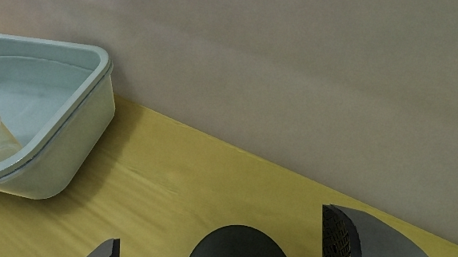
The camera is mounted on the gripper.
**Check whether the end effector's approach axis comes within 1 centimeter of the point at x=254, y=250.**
no

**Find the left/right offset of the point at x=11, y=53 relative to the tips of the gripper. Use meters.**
It comes to 0.254 meters to the left.

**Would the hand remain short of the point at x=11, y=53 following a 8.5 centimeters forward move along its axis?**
yes

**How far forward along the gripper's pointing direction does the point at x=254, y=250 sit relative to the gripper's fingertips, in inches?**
1.2 inches along the approach axis.

